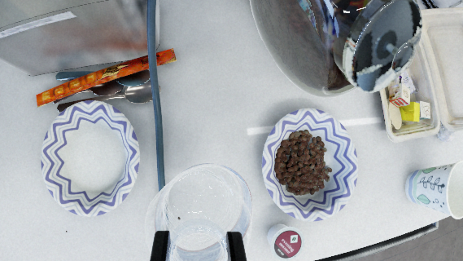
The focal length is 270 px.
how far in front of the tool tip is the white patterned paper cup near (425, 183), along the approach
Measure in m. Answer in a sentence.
Depth-wise, along the approach, the white patterned paper cup near (425, 183) lies in front of the fingers by 0.188 metres.

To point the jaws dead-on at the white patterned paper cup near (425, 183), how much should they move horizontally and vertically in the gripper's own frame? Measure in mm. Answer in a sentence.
The in-plane displacement from the gripper axis to the white patterned paper cup near (425, 183) amounts to 361 millimetres to the right and 85 millimetres down.

